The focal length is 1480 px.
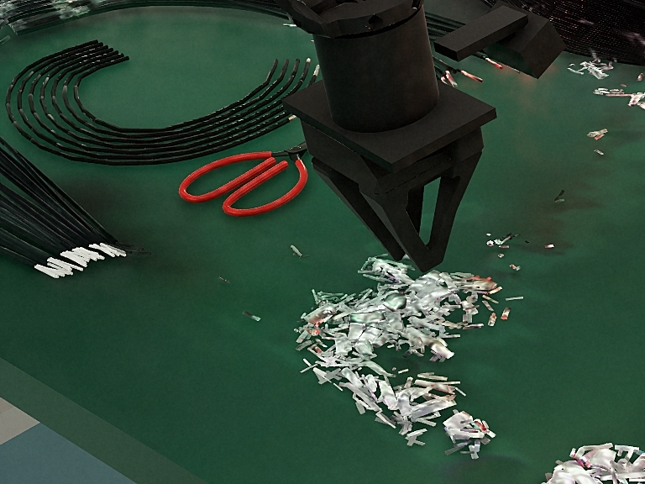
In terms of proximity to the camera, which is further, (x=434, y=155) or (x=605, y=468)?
(x=434, y=155)

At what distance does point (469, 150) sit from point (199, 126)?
1.119 feet

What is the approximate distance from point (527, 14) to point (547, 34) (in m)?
0.02

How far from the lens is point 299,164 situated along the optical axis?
0.98 meters

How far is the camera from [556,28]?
1129mm

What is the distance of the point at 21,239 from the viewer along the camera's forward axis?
911mm

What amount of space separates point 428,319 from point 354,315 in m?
0.04

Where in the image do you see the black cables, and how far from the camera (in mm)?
[39, 120], 1075 mm

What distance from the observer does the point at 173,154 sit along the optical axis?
3.325ft

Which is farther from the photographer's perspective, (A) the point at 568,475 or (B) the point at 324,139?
(B) the point at 324,139

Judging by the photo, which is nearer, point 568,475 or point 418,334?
point 568,475

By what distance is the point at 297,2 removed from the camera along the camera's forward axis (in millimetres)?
713

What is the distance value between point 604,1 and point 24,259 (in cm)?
46.7

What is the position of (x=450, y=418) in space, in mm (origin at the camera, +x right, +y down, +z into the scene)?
(62, 86, 717)

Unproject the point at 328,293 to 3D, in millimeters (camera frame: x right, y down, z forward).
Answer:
(4, 29, 830)

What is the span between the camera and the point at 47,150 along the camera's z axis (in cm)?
103.3

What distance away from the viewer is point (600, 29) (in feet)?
3.60

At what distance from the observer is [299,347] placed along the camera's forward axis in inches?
31.13

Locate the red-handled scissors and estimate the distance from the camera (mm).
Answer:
[253, 172], 976 mm
